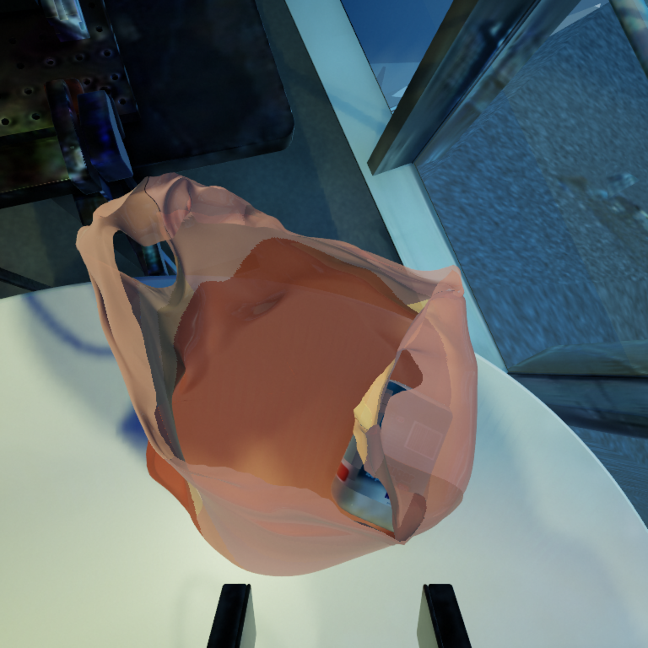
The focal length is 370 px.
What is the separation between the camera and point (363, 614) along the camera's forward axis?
0.278 meters

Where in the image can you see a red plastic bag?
(248, 328)

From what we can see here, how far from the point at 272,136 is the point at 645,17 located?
662 millimetres

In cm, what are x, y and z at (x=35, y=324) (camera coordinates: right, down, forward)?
(-20.3, 0.0, 25.8)

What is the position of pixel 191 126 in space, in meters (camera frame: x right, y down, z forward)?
(-0.135, -0.201, 0.373)

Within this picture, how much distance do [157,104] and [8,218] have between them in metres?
1.240

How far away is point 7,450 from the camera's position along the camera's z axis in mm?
247

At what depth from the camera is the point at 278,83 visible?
0.395 metres

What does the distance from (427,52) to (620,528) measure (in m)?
1.078

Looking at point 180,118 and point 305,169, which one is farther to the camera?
point 305,169

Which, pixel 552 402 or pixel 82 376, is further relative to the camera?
pixel 552 402

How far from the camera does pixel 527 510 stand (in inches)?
12.27

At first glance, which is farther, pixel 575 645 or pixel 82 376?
pixel 575 645

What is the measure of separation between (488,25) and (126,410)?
3.599 feet

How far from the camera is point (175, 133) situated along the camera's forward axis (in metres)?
0.369

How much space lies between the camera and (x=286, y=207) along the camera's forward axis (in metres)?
1.399

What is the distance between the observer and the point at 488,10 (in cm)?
80.2

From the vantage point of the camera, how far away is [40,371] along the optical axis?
0.838ft
